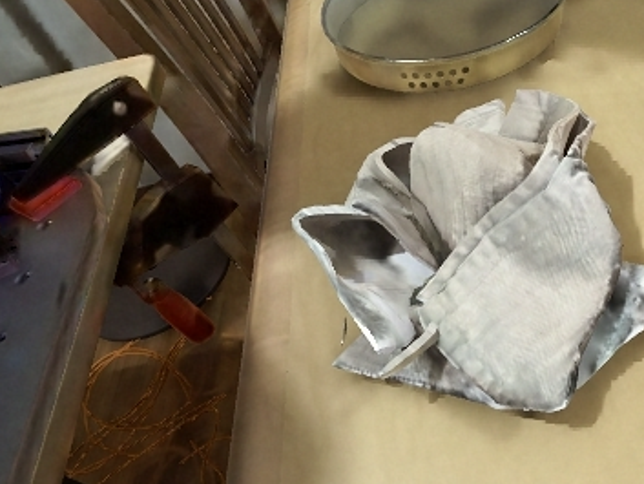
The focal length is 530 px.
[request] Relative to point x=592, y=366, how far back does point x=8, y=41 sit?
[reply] 103.3 cm.
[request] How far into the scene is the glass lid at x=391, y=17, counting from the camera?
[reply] 38.4 cm.
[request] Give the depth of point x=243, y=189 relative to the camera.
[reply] 74.5 cm.
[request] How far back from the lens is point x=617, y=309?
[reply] 21.2 cm.
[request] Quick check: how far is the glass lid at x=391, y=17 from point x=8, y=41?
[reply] 113.7 cm.
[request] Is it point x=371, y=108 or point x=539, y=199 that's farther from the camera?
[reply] Point x=371, y=108.
